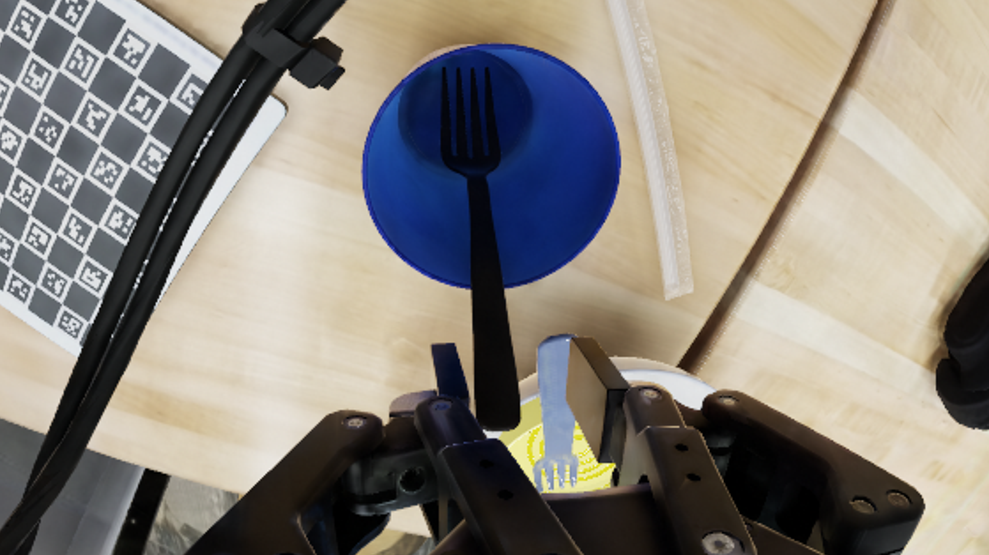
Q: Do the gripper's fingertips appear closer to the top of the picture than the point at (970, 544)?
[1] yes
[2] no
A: 1
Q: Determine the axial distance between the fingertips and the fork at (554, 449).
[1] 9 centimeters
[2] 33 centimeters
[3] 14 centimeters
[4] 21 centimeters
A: 1
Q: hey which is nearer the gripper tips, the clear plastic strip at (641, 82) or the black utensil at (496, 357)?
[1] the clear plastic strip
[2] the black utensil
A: 2
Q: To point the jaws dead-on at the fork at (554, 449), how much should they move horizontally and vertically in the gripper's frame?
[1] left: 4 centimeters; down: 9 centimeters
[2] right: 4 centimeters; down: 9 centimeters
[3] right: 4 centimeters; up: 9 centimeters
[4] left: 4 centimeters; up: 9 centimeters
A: 2
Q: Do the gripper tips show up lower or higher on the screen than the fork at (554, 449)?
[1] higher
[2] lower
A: 1
